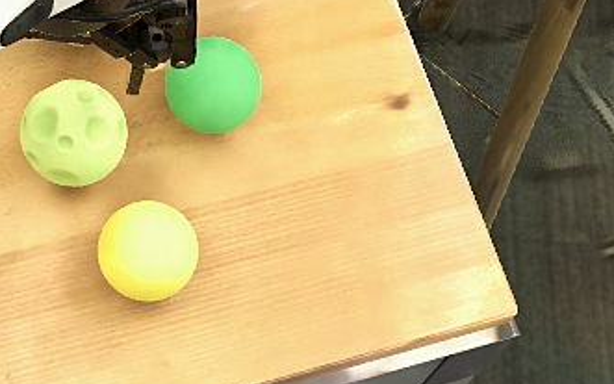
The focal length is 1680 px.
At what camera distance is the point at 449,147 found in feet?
3.634

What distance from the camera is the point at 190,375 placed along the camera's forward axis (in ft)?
3.314

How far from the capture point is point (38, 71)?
1.070 meters

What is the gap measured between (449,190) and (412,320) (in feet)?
0.312

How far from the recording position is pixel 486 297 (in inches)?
42.12

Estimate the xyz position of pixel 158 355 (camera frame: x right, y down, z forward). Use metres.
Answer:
(-0.090, 0.099, 1.011)

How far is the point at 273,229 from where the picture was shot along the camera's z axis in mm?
1059

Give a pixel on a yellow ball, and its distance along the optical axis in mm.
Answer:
(134, 238), 977 mm

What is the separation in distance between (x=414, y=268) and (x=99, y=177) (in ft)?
0.687

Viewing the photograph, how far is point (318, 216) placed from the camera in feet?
3.507

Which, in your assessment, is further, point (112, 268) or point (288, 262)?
point (288, 262)

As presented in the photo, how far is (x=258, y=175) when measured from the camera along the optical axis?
107.2 cm

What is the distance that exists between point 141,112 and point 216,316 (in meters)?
0.144

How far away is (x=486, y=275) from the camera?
107.6 cm

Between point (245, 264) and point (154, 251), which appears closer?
point (154, 251)

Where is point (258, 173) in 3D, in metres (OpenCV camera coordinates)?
(-0.031, -0.012, 1.073)

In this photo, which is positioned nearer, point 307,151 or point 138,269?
point 138,269

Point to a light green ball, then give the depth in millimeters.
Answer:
(88, 140), 993 millimeters

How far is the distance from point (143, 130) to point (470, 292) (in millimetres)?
232
